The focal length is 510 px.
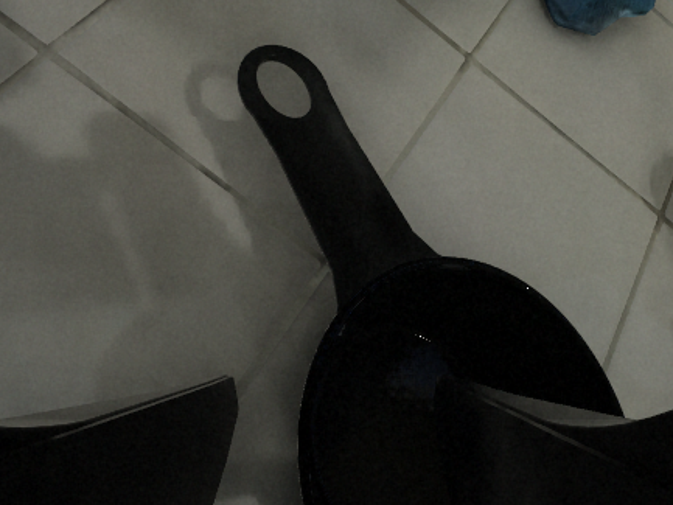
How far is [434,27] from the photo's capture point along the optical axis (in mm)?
211

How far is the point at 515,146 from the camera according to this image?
8.16 inches

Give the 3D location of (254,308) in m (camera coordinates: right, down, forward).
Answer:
(-0.025, 0.017, 0.162)

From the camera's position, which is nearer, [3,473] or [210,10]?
[3,473]

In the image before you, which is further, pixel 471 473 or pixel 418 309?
pixel 418 309

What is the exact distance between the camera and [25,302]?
145 millimetres

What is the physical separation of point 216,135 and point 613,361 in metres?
0.17

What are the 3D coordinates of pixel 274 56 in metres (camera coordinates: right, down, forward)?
(-0.017, -0.053, 0.136)

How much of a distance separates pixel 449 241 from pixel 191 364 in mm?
99

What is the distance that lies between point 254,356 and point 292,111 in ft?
0.28

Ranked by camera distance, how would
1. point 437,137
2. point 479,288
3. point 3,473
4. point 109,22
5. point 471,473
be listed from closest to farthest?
point 3,473 < point 471,473 < point 479,288 < point 109,22 < point 437,137

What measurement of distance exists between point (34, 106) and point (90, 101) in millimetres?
15

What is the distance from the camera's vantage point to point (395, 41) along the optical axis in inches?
7.97

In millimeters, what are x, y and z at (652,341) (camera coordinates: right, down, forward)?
(129, 36, 204)

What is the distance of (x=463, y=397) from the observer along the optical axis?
3.56 inches

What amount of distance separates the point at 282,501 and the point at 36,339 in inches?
3.24

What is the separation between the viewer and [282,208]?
0.564 feet

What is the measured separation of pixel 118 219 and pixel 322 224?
70 mm

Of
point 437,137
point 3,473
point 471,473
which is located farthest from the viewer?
point 437,137

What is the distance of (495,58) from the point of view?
0.22 metres

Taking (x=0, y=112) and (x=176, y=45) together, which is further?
(x=176, y=45)

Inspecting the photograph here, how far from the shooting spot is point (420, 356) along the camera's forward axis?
6.73 inches

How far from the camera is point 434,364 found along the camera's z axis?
0.17m
